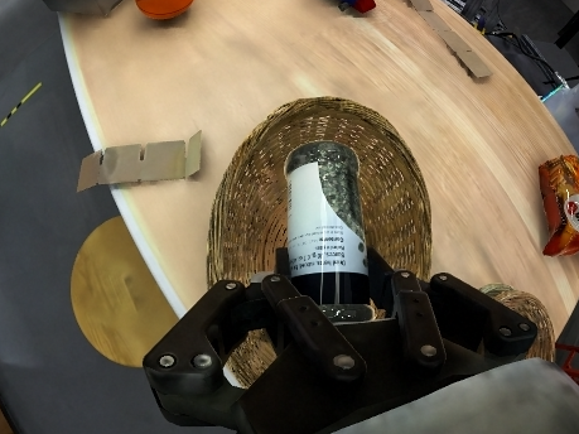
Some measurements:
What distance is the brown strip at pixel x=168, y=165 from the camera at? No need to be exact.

I'd say 0.26 metres.

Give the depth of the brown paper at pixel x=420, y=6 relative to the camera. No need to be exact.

Maybe 0.34 metres.

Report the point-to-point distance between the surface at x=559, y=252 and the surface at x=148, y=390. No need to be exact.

Around 1.51 metres.

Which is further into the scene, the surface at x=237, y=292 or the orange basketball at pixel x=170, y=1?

It would be the orange basketball at pixel x=170, y=1.

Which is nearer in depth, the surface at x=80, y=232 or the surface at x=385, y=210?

The surface at x=385, y=210, by the look of it.

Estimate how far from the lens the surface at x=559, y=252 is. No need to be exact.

Looks like 0.24 metres.

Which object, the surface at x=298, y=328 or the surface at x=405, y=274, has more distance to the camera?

The surface at x=405, y=274 is farther.

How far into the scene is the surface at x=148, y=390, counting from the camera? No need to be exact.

The camera is 1.06 metres from the surface at x=148, y=390.

